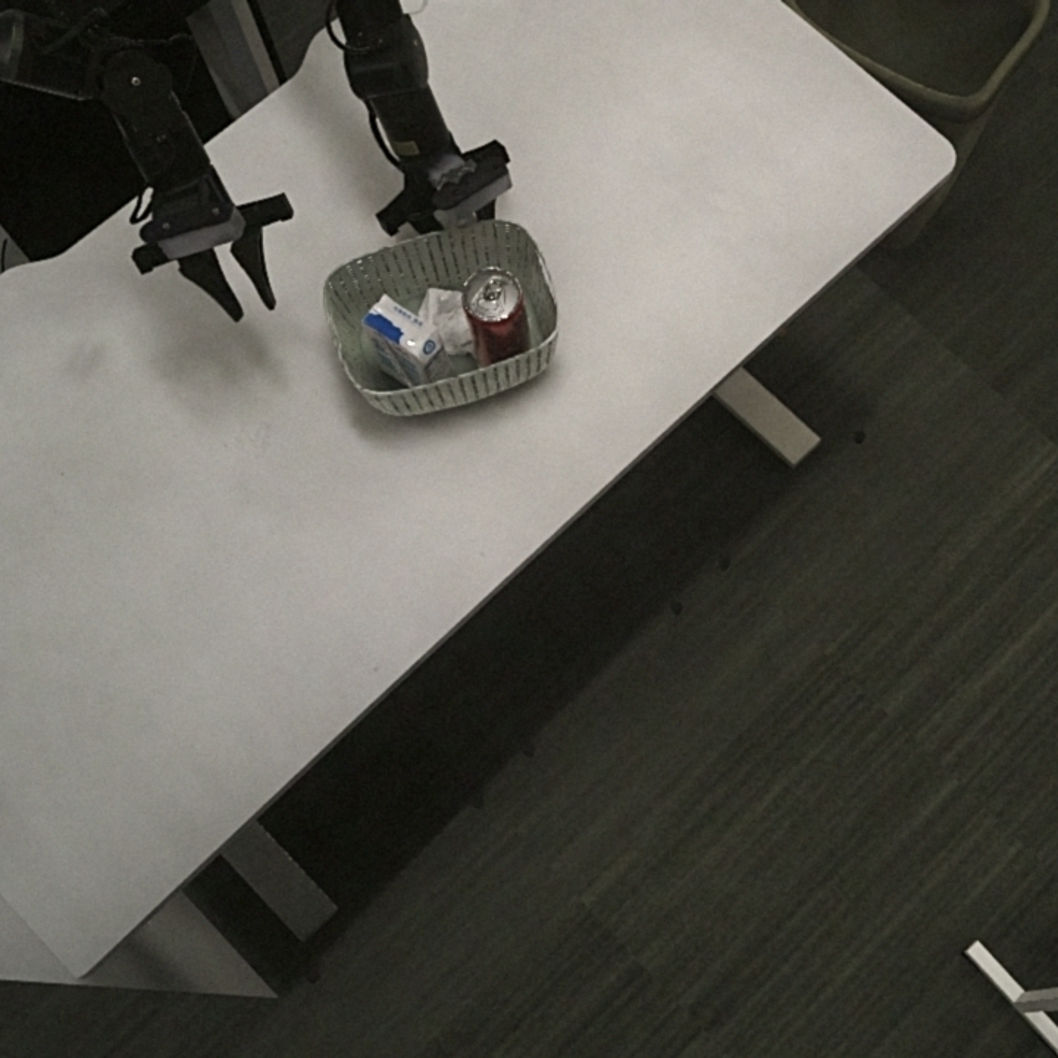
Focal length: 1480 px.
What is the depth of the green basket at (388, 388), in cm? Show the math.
Physical span ≈ 21.7 cm
Opposite edges: (336, 352), (553, 285)
Span in the image = √((553 - 336)² + (352 - 285)²) = 227 px
Distance from the camera = focal length × physical span / span in the image = 1480 × 21.7 / 227 = 141.5 cm
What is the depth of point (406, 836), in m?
2.073
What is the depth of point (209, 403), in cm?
146.8
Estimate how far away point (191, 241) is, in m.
1.240
